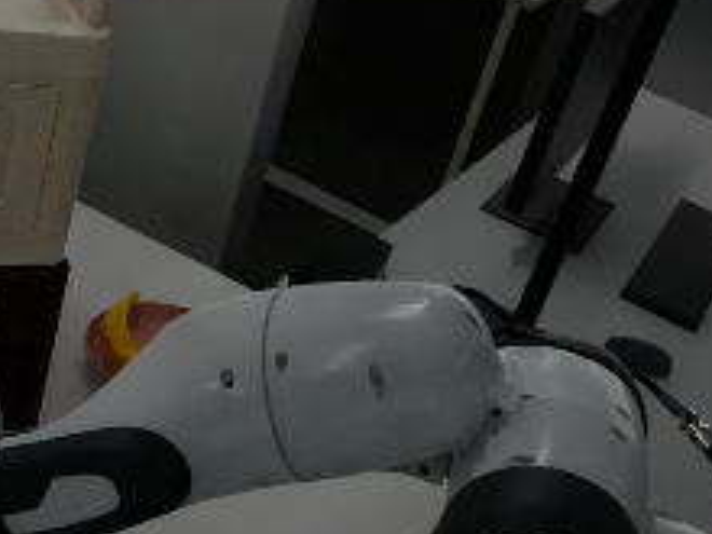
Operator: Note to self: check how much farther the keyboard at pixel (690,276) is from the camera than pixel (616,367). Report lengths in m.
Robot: 1.47 m more distance.
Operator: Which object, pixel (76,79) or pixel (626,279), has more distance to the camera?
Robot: Pixel (626,279) sits farther back.
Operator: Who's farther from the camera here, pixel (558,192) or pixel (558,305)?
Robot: pixel (558,192)
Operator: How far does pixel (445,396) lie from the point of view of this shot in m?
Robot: Roughly 0.72 m.
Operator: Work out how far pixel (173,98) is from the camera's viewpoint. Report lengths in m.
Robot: It's roughly 2.14 m from the lens.
